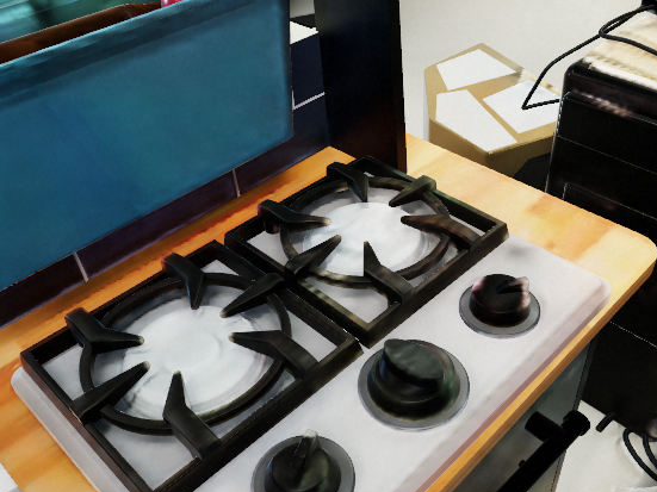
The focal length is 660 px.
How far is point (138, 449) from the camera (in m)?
0.330
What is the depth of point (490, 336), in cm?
38.0
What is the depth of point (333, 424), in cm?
33.9
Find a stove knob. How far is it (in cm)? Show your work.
Pixel: (402, 392)
Edges: (373, 361), (455, 401)
Apparent span = √((455 − 373)² + (401 − 361)²) = 91 px
True span ≈ 4.8 cm
Depth = focal length × true span / apparent span = 660 × 4.8 / 91 = 34.8 cm
